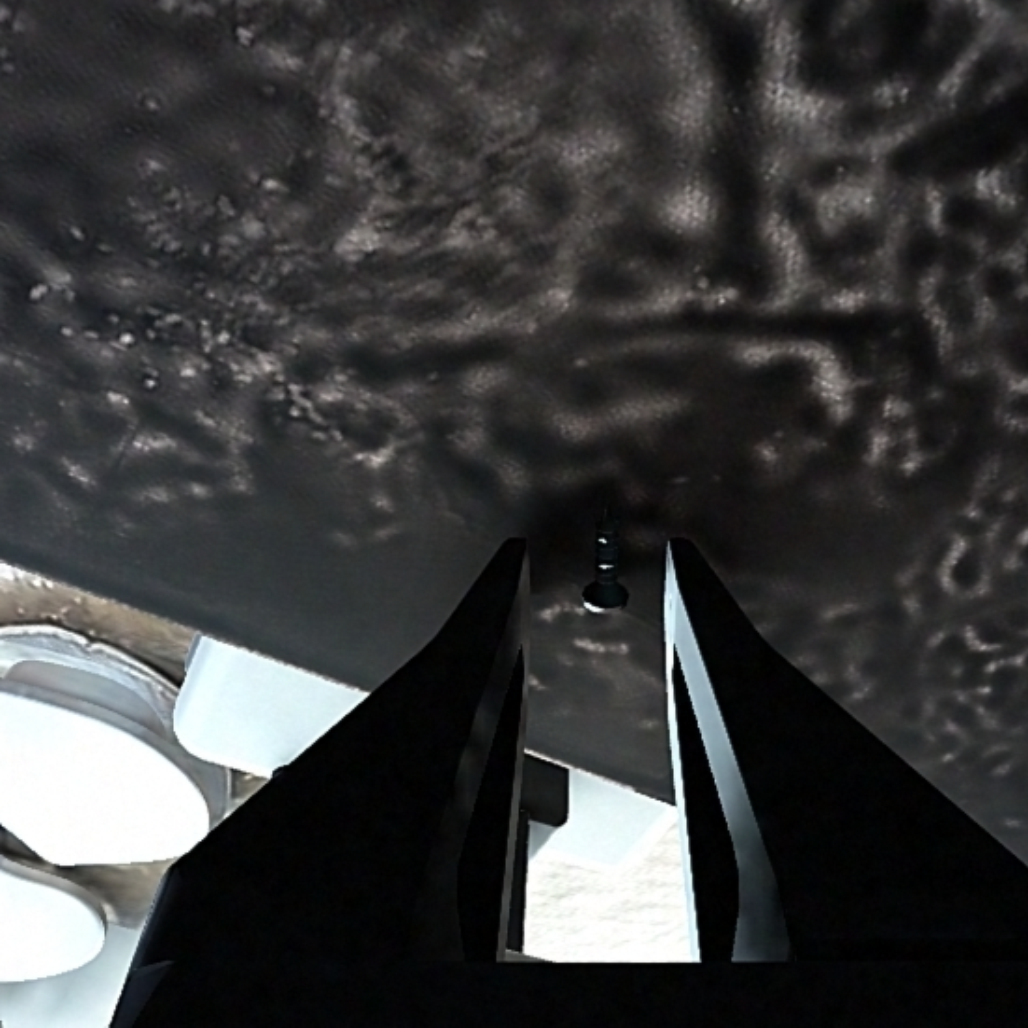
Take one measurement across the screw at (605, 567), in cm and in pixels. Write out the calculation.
Actual span ≈ 1.5 cm
Edges: (605, 507), (605, 613)
Apparent span = 613 - 507 = 106 px
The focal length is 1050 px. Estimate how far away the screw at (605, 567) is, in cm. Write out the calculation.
Depth = focal length * actual span / apparent span = 1050 * 1.5 / 106 = 14.9 cm
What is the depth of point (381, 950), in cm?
7.1
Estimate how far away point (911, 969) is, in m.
0.070
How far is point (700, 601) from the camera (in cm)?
12.4
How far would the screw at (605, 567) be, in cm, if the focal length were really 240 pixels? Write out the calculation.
Depth = focal length * actual span / apparent span = 240 * 1.5 / 106 = 3.4 cm
